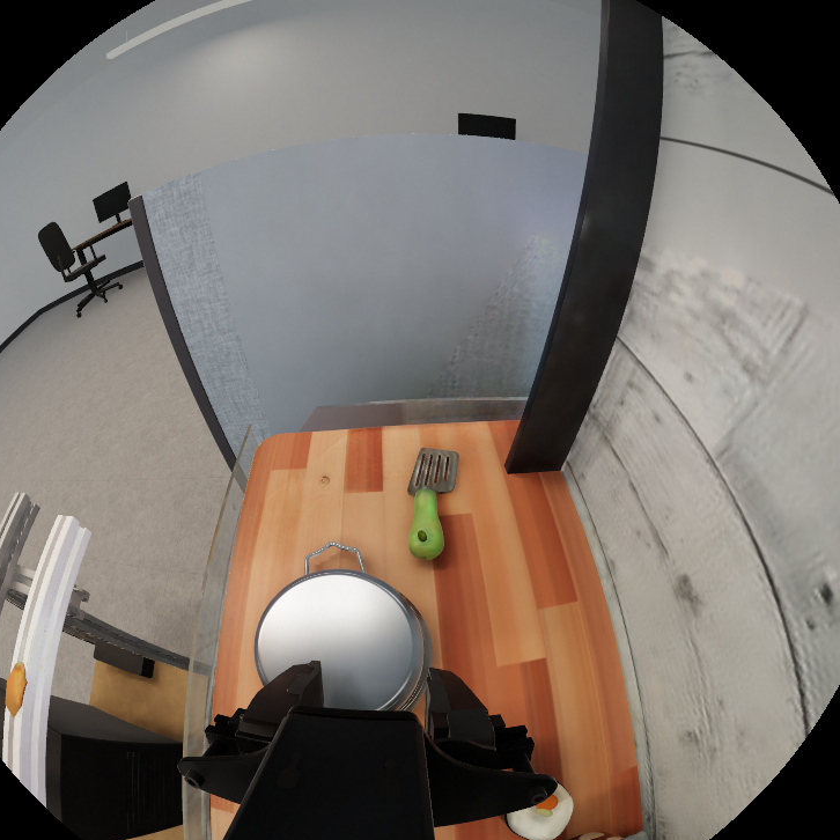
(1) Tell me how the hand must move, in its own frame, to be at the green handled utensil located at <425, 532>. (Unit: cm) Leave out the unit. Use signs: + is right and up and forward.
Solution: 2.6, 5.5, 7.4
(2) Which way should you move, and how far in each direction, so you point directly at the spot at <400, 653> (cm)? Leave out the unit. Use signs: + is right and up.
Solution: 1.1, 0.2
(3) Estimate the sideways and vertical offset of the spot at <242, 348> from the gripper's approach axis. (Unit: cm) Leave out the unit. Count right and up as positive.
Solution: -15.1, 21.9
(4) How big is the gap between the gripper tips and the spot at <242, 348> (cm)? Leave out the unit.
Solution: 32.8
